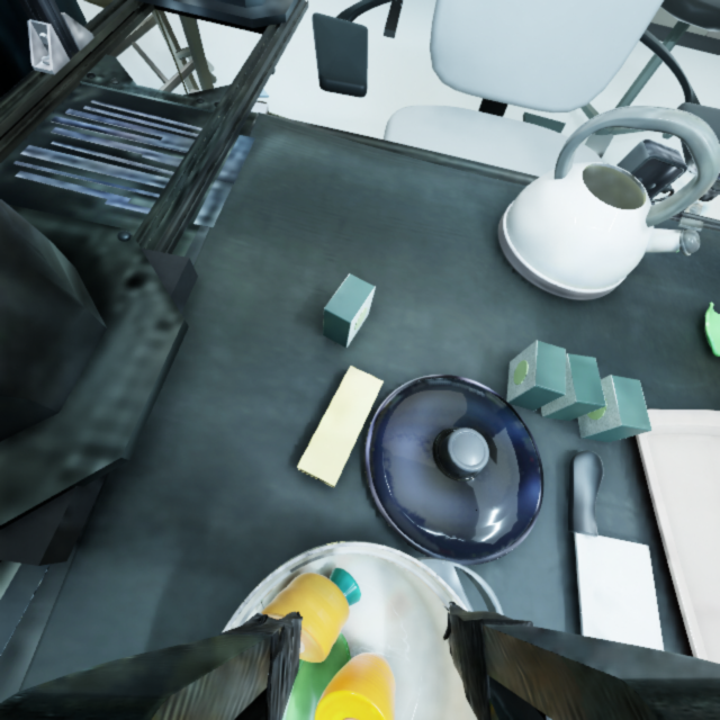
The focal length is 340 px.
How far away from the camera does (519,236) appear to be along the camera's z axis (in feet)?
0.98

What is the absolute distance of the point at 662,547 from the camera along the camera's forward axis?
0.23 metres

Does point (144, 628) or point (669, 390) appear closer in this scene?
point (144, 628)

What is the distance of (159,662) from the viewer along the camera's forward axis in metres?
0.06

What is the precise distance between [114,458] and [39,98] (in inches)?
14.56

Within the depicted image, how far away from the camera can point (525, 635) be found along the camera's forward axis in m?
0.07

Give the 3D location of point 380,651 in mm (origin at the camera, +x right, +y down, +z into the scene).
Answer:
(11, 154, 181)

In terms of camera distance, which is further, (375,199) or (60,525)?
(375,199)

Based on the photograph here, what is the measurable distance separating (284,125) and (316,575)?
0.41 m

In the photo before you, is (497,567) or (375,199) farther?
(375,199)

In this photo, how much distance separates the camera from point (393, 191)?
1.118 feet

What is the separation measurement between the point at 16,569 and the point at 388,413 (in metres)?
0.22

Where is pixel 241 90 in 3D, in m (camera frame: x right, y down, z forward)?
(-0.122, -0.276, 0.351)

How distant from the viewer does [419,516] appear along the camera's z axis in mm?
203

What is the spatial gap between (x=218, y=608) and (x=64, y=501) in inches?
3.73

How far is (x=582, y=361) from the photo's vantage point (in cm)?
23.5

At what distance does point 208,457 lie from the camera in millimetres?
215
